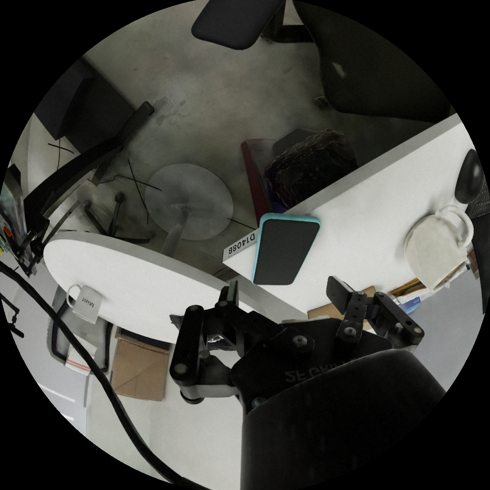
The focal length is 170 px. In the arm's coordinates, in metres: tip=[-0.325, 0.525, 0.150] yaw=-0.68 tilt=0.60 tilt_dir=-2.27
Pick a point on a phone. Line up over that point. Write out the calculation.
Phone: pixel (289, 238)
Spot straight below the gripper: (276, 242)
Gap right in the picture ≈ 0.015 m
Gap up in the picture ≈ 0.007 m
Picture right, in the arm's axes = (cos(yaw), sin(yaw)) = (cos(-0.68), sin(-0.68)) = (0.778, -0.629)
Picture up, in the arm's axes = (-sin(yaw), cos(yaw)) = (0.629, 0.778)
Move = gap right * picture right + gap up * picture up = 0.015 * (0.778, -0.629) + 0.007 * (0.629, 0.778) = (0.016, -0.004) m
Goal = tip + move = (-0.325, 0.525) + (0.016, -0.004) = (-0.309, 0.521) m
Length of the move = sqrt(0.016^2 + (-0.004)^2) = 0.016 m
Lined up before moving (within 0.02 m)? 0.016 < 0.02, so yes
